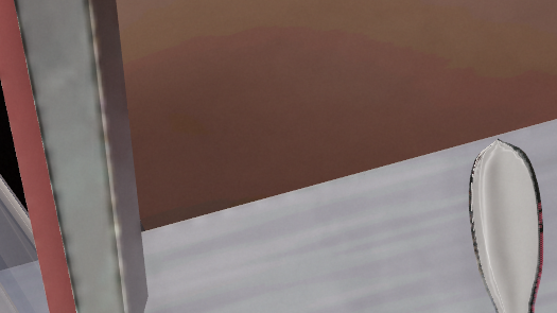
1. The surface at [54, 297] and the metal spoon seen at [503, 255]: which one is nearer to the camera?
The surface at [54, 297].
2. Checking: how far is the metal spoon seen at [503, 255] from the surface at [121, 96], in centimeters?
About 10.9cm.
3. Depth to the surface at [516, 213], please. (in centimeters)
About 22.0cm.
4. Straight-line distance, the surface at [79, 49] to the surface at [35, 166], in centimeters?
About 1.3cm.
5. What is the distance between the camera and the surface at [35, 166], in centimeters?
About 11.6cm.
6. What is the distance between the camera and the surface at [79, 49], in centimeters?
About 11.2cm.
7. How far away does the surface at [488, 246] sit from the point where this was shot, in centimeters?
About 21.7cm.
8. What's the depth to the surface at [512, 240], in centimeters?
About 21.6cm.
